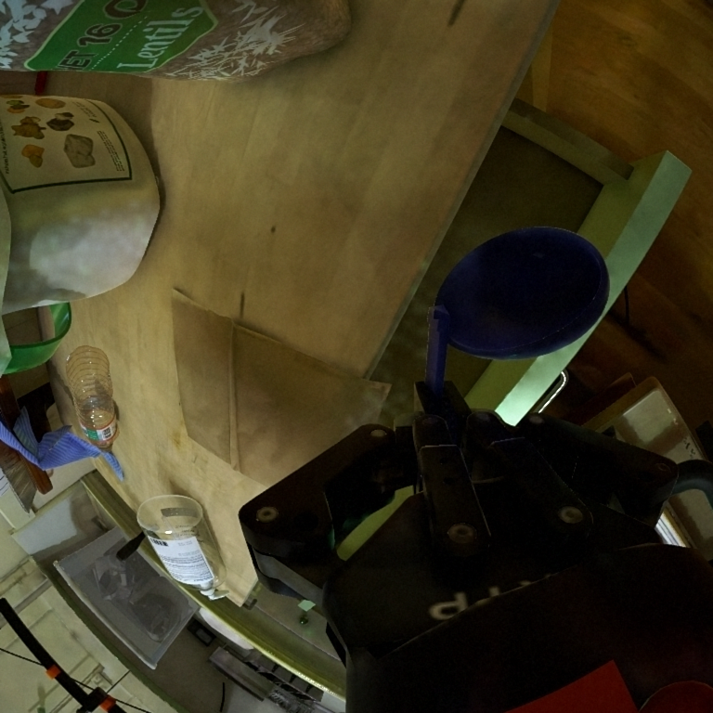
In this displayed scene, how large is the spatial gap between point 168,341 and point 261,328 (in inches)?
5.11

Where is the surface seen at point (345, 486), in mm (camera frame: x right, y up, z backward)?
(-3, -37, -100)

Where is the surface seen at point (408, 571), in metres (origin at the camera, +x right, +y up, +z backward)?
(0.011, -0.044, -0.066)

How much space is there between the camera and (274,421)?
29.3 centimetres

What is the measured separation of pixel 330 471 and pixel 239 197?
0.656 ft

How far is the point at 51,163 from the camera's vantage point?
0.162m

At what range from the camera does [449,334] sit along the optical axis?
147mm

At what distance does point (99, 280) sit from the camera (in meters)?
0.252

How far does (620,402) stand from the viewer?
282 mm

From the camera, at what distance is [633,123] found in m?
0.639

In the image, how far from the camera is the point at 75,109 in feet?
0.641

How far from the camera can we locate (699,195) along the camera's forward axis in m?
0.618

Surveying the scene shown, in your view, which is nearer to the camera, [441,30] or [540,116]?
[441,30]

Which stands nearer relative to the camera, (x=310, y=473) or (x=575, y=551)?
(x=575, y=551)

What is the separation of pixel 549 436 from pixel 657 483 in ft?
0.135

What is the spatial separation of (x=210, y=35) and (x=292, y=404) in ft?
0.791

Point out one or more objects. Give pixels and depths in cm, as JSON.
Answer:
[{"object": "dark blue ladle", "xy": [550, 273], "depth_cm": 14.5}, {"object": "clear plastic bottle", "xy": [104, 426], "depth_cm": 43.0}, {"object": "blue striped cloth", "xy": [79, 448], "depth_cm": 53.3}]

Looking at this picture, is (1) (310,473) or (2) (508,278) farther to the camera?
(2) (508,278)
